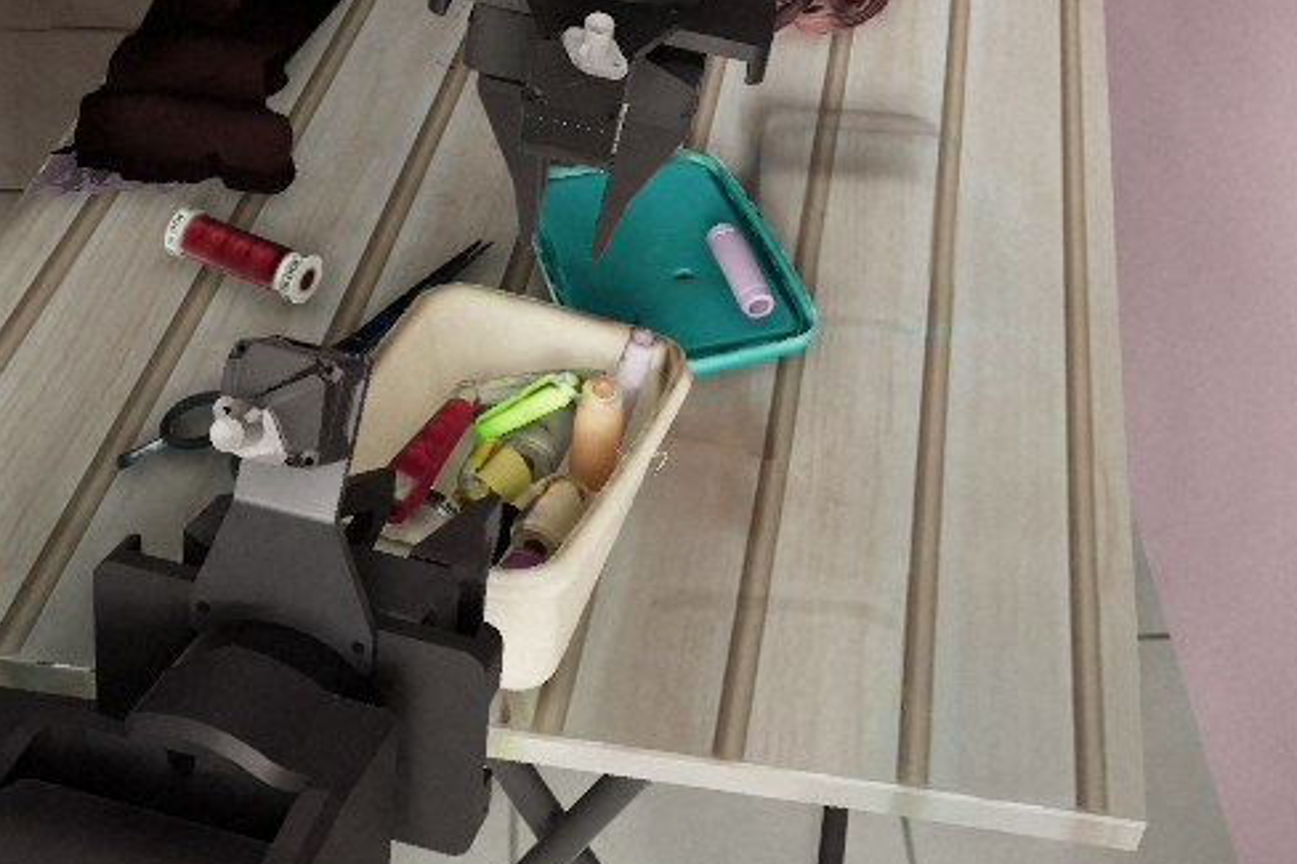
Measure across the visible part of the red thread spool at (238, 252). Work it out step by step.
Physical size ≈ 6.1 cm
Edge pixels: (170, 225), (318, 284)
Apparent size = √((318 - 170)² + (284 - 225)²) = 159 px
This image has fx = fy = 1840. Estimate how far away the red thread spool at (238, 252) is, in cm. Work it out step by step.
Distance = focal length · physical size / apparent size = 1840 · 6.1 / 159 = 70.6 cm
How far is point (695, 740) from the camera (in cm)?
57.8
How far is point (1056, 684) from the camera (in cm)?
61.3
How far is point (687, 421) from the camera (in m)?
0.686
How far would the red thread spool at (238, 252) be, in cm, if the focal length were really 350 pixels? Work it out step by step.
Distance = focal length · physical size / apparent size = 350 · 6.1 / 159 = 13.4 cm
